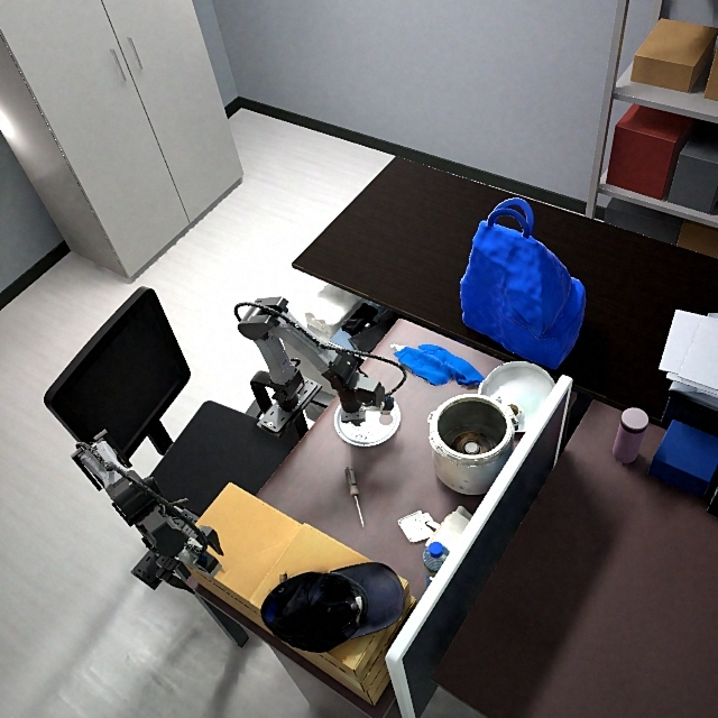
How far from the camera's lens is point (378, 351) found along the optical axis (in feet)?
7.468

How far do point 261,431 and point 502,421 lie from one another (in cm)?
93.7

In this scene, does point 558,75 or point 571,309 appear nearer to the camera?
point 571,309

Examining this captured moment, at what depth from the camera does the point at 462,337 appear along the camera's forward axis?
2.241 meters

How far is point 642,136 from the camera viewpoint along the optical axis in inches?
105.84

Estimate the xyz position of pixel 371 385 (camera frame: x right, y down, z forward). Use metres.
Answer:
(0.033, 0.067, 1.885)

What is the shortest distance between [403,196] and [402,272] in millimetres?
381

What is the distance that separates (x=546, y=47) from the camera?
3.096 m

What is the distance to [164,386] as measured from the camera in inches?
97.81

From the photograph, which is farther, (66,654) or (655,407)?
(66,654)

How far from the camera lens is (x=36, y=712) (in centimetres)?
245.6

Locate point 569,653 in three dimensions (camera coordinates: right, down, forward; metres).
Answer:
(0.474, 0.664, 1.666)

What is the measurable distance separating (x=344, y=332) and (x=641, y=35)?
1.649 metres

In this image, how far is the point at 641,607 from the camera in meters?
1.708

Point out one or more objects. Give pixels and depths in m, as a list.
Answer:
- blue cloth (439, 360): 2.194 m
- dark cap (310, 619): 1.522 m
- blue box (691, 447): 1.851 m
- pink cylindrical container (626, 431): 1.833 m
- white container (465, 458): 1.789 m
- blue bag (505, 306): 2.047 m

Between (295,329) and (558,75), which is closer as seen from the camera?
(295,329)

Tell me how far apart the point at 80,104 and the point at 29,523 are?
1.708 metres

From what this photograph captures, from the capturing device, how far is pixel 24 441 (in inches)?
124.62
